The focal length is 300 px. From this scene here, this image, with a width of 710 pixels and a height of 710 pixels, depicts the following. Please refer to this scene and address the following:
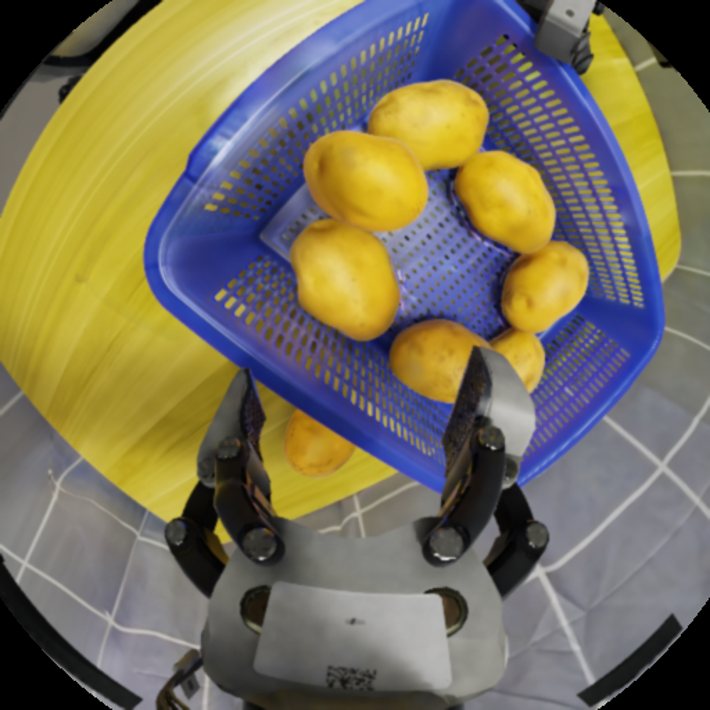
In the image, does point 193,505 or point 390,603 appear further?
point 193,505

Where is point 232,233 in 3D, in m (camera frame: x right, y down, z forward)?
(-0.082, -0.081, 0.175)

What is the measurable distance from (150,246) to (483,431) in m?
0.16

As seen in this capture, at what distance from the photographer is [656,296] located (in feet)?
0.49

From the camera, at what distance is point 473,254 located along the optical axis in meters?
0.23

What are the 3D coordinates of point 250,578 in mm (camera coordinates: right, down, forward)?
(-25, 53, 53)

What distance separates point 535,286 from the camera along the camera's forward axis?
19.5 cm

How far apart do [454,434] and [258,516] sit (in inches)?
3.36

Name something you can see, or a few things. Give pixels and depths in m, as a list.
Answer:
- yellow potato [359,182]: 0.120 m
- blue plastic basket [214,257]: 0.160 m

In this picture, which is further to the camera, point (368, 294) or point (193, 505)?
point (368, 294)

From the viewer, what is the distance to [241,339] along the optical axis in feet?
0.47

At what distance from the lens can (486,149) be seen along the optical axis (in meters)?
0.19

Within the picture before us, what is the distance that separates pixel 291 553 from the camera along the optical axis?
58 mm

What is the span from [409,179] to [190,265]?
120 mm

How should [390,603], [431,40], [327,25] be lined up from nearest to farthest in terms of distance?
[390,603]
[327,25]
[431,40]

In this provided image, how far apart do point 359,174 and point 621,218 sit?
0.629ft

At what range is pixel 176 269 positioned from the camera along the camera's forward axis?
0.13 metres

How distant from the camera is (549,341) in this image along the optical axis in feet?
0.89
